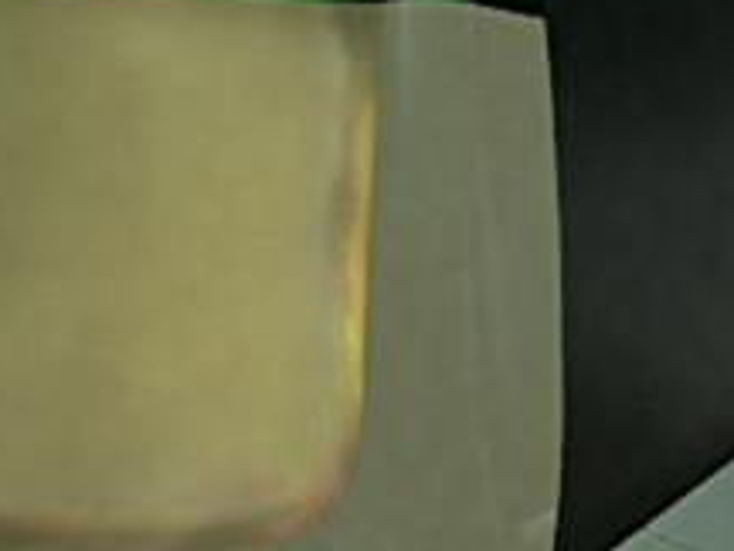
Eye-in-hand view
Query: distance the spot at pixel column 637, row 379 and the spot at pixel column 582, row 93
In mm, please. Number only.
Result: 70
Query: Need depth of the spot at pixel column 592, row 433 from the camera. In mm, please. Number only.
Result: 375
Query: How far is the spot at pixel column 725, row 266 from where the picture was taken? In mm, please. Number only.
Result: 385
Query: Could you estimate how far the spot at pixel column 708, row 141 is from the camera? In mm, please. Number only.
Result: 381
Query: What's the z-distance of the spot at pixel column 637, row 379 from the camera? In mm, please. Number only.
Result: 378
